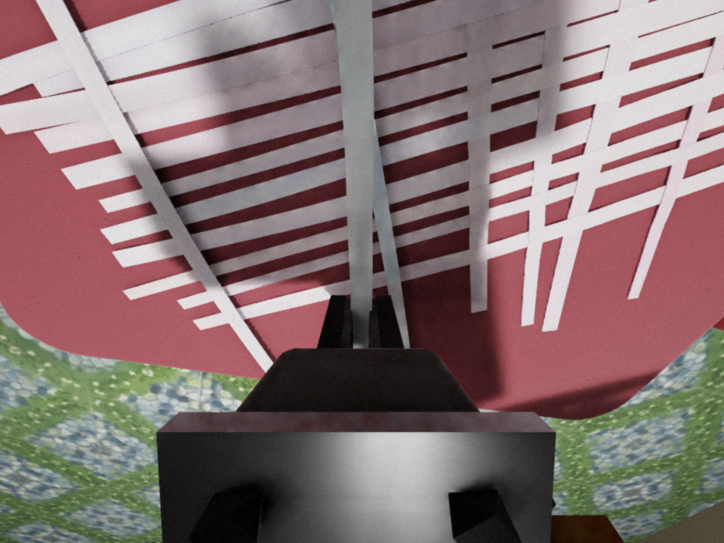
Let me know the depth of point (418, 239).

Roughly 0.123 m.

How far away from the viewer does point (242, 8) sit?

Roughly 0.080 m.

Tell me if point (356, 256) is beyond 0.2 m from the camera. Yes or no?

No.

